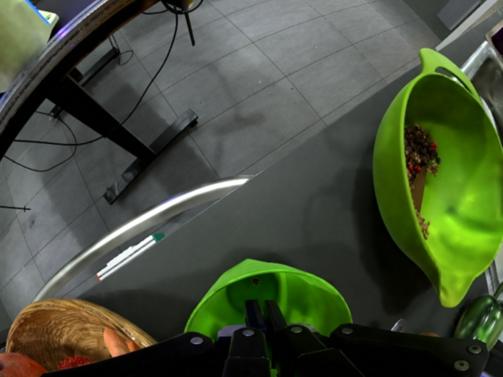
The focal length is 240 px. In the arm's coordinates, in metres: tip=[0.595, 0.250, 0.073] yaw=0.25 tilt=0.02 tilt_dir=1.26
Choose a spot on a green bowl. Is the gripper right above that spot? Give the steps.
Green bowl: at (470, 203)
Going straight down, the gripper lands at: (248, 278)
Gap right in the image ≈ 0.265 m
Gap up in the image ≈ 0.060 m
Image right, in the arm's axes = (cos(yaw), sin(yaw)) = (cos(0.25), sin(0.25)) = (0.969, 0.247)
Image up, in the arm's axes = (-sin(yaw), cos(yaw)) = (-0.247, 0.969)
Move = gap right × image right + gap up × image up = 0.265 × (0.969, 0.247) + 0.060 × (-0.247, 0.969) = (0.242, 0.124) m
Goal = tip + move = (0.595, 0.250) + (0.242, 0.124) = (0.837, 0.374) m
Length of the move = √(0.242² + 0.124²) = 0.272 m
Lined up (within 0.02 m)? 0.272 ≥ 0.02, so no
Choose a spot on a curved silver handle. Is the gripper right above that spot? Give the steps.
Curved silver handle: at (95, 247)
Going straight down, the gripper lands at: (248, 278)
Gap right in the image ≈ -0.206 m
Gap up in the image ≈ 0.011 m
Image right, in the arm's axes = (cos(yaw), sin(yaw)) = (cos(0.25), sin(0.25)) = (0.969, 0.247)
Image up, in the arm's axes = (-sin(yaw), cos(yaw)) = (-0.247, 0.969)
Move = gap right × image right + gap up × image up = -0.206 × (0.969, 0.247) + 0.011 × (-0.247, 0.969) = (-0.202, -0.040) m
Goal = tip + move = (0.595, 0.250) + (-0.202, -0.040) = (0.393, 0.210) m
Length of the move = √((-0.202)² + (-0.040)²) = 0.206 m
Lined up (within 0.02 m)? 0.206 ≥ 0.02, so no
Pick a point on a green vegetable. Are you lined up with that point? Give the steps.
Green vegetable: at (467, 317)
Going straight down, the gripper lands at: (248, 278)
Gap right in the image ≈ 0.294 m
Gap up in the image ≈ -0.092 m
Image right, in the arm's axes = (cos(yaw), sin(yaw)) = (cos(0.25), sin(0.25)) = (0.969, 0.247)
Image up, in the arm's axes = (-sin(yaw), cos(yaw)) = (-0.247, 0.969)
Move = gap right × image right + gap up × image up = 0.294 × (0.969, 0.247) + (-0.092) × (-0.247, 0.969) = (0.308, -0.017) m
Goal = tip + move = (0.595, 0.250) + (0.308, -0.017) = (0.903, 0.233) m
Length of the move = √(0.308² + (-0.017)²) = 0.308 m
Lined up (within 0.02 m)? 0.308 ≥ 0.02, so no
